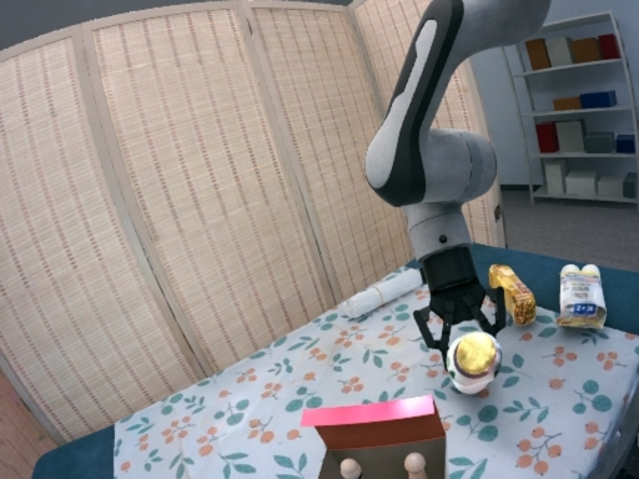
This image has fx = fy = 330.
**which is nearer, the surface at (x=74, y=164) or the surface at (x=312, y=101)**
The surface at (x=74, y=164), by the look of it.

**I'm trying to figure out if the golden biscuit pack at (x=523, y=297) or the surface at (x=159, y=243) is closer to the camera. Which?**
The golden biscuit pack at (x=523, y=297) is nearer.

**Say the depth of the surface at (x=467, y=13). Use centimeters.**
The surface at (x=467, y=13) sits about 24.8 centimeters away.

